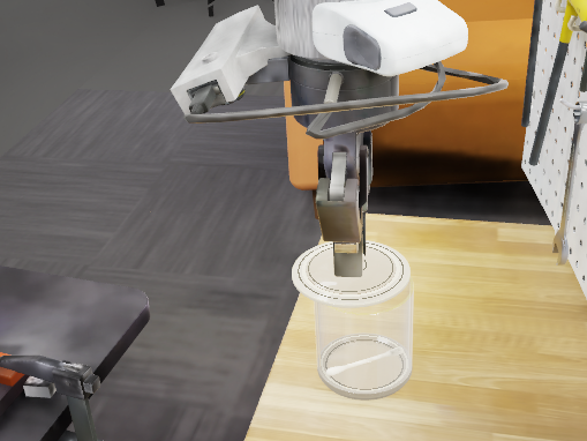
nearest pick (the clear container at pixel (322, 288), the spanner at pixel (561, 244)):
clear container
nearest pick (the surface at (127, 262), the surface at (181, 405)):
surface at (181, 405)
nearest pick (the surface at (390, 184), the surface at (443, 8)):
surface at (443, 8)
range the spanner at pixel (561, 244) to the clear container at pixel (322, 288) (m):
0.27
